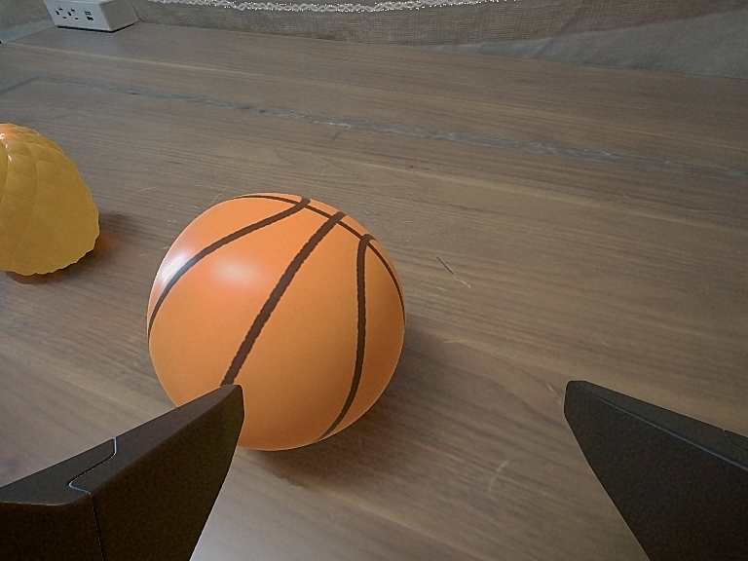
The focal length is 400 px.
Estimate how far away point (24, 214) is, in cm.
26.4
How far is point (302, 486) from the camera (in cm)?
19.7
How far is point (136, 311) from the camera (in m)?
0.277
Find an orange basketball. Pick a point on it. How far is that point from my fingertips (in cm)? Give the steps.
Where the fingertips would meet: pixel (405, 401), depth ≈ 10.9 cm
Orange basketball: pixel (322, 364), depth ≈ 14.6 cm
Forward = object depth − fingertip depth = 14.6 − 10.9 = 3.7 cm
Right of the fingertips ≈ -2.7 cm
Down from the fingertips ≈ -0.2 cm
Distance = √(forward² + right² + down²) = √(3.7² + (-2.7)² + (-0.2)²) = 4.6 cm
